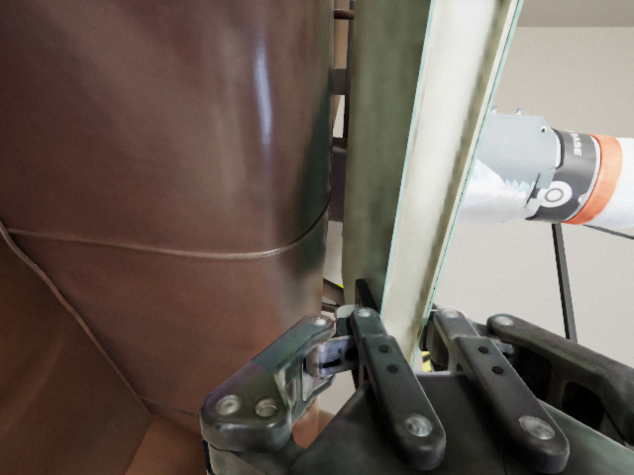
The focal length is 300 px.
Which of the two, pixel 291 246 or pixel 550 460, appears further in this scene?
pixel 291 246

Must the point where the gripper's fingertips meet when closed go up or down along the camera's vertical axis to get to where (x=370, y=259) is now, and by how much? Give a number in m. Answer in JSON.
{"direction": "up", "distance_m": 0.022}

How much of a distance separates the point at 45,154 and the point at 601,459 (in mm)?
264

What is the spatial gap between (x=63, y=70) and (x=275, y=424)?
0.182 metres

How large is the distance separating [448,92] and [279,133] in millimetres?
97

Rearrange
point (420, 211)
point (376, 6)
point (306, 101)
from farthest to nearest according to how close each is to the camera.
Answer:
point (306, 101) > point (376, 6) > point (420, 211)

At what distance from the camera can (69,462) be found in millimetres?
261

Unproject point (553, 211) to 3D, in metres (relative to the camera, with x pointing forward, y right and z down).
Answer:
(0.367, 0.291, -0.032)

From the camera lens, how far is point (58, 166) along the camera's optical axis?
0.177m

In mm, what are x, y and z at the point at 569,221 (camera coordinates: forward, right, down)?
(382, 323, -21)

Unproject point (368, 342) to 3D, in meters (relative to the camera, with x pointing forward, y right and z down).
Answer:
(0.095, 0.016, 0.034)

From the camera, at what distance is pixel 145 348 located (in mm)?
299

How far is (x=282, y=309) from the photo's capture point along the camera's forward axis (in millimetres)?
248

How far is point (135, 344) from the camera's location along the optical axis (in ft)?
0.979

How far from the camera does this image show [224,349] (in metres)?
0.270

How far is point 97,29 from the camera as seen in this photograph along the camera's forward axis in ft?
0.428

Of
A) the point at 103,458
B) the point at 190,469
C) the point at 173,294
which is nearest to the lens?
the point at 173,294

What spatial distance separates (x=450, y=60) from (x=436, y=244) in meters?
0.059

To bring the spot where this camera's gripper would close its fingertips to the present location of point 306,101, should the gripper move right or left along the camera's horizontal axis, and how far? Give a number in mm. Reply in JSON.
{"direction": "left", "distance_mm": 44}

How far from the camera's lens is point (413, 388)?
7.6 centimetres

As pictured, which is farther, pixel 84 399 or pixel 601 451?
pixel 84 399

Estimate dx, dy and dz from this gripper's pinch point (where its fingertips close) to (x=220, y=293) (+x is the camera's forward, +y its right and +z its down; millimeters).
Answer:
(58, -111, 10)

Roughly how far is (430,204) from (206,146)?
0.117 m

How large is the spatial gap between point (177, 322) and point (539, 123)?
1.471 feet

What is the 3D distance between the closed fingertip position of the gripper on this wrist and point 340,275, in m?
1.981

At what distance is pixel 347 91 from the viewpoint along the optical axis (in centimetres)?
68.9

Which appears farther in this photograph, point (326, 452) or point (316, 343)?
point (316, 343)
